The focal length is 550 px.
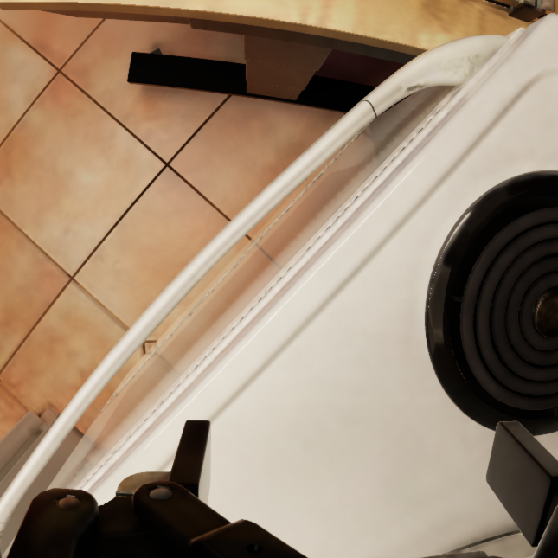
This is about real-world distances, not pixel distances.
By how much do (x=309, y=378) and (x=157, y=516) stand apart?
0.263 m

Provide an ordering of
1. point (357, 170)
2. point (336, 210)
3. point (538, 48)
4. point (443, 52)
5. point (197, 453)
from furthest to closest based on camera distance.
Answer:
1. point (357, 170)
2. point (336, 210)
3. point (443, 52)
4. point (538, 48)
5. point (197, 453)

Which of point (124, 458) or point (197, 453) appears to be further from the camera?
point (124, 458)

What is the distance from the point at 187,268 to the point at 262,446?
14.2 centimetres

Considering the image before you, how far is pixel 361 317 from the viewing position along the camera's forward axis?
1.145 feet

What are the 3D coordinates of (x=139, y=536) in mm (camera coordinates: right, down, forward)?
(-28, 51, 98)

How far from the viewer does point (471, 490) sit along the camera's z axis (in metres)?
0.373

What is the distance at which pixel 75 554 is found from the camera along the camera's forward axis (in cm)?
8.5

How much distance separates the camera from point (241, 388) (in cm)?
34.9

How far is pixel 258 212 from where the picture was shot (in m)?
0.397

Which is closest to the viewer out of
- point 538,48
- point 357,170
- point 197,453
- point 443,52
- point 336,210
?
point 197,453

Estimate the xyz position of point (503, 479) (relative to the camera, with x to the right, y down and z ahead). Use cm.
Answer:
(6.6, 5.7, 14.2)

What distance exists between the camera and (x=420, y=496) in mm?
371

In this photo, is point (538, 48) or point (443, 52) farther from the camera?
point (443, 52)

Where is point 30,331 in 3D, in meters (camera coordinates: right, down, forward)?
(-0.616, 0.128, 1.255)

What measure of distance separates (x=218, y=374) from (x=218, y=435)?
46mm

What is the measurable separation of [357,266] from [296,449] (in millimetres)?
132

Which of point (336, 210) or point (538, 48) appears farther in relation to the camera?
point (336, 210)

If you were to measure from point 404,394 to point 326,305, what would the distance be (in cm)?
8.3

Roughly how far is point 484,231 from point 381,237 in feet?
0.256

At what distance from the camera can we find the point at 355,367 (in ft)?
1.161

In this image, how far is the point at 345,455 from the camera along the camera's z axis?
363 millimetres

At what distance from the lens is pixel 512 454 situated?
0.139 metres
